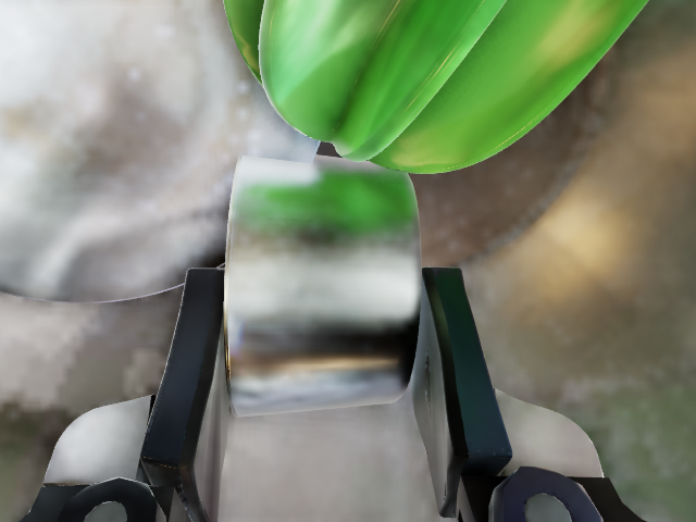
I need the actual distance from the spot at pixel (317,75) to the spot at pixel (20,274), not the on-screen one. Reply in plain English.
Answer: My estimate is 6.0 centimeters.
Depth to the spot at pixel (414,318), please. Reply in plain English.
Answer: 8.8 centimeters, roughly.
Would you say the spot at pixel (264,282) is behind the spot at pixel (546,206), depth-wise, from the camera's view? Yes or no?
Answer: No
Estimate, in the real 3D scene, the distance from the spot at pixel (264,282) to the spot at pixel (0,489). Reply in plain English.
Answer: Best guess: 6.7 centimeters.
